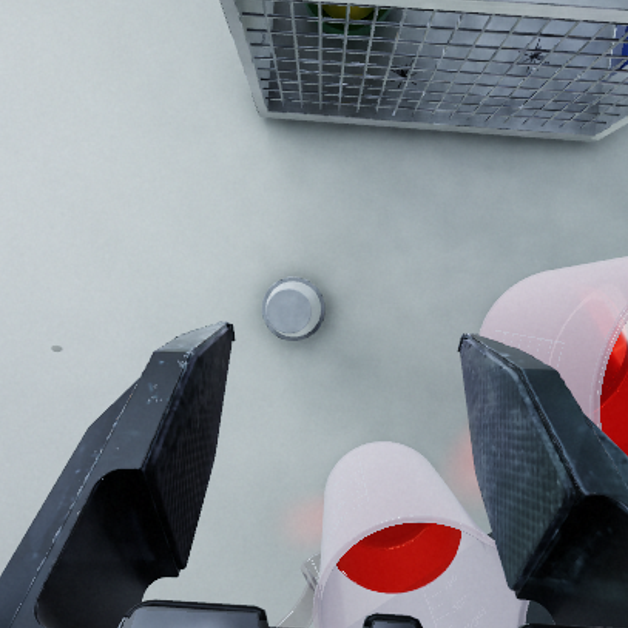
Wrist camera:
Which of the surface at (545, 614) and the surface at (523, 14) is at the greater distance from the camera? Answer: the surface at (545, 614)
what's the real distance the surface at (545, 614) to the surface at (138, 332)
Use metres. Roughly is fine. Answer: 1.28m
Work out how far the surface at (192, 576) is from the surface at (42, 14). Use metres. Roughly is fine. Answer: 0.31m
